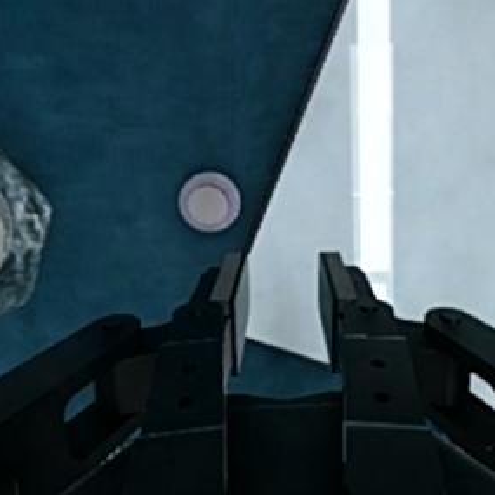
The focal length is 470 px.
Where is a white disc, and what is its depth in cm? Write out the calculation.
Position in the image: (217, 211)
Edge pixels: (178, 201), (239, 201)
Size in pixels = 239 - 178 = 61 px
Real size ≈ 3.0 cm
Distance from the camera = focal length × real size / size in pixels = 470 × 3.0 / 61 = 23.1 cm
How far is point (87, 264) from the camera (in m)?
0.24
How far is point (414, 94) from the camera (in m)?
0.23
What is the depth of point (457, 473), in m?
0.07
